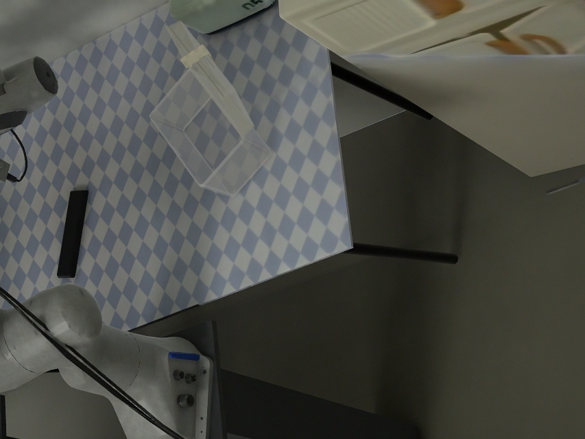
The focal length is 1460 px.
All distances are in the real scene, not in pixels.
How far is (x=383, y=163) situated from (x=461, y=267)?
331 mm

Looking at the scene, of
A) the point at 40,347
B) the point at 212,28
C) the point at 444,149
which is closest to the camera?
the point at 40,347

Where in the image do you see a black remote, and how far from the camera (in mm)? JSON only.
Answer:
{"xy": [68, 268], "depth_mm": 2684}

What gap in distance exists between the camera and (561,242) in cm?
294.8

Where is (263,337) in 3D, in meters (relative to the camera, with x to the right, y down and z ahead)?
(-0.066, 0.268, 3.326)

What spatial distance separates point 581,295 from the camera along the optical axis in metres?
2.89

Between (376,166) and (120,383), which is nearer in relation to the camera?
(120,383)

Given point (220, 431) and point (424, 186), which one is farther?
point (424, 186)

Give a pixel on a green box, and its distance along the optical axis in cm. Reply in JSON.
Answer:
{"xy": [247, 8], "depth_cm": 256.2}

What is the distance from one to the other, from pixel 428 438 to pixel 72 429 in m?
1.01

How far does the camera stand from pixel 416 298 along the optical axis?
3114 mm

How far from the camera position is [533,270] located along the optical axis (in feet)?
9.74

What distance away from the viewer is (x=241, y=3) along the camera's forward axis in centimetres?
254.5

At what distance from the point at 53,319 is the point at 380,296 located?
45.91 inches

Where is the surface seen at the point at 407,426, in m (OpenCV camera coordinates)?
(0.235, 0.423, 2.987)

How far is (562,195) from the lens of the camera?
297.4cm

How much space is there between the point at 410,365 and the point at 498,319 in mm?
223

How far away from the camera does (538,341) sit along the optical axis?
114.96 inches

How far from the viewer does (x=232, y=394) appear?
251.5 cm
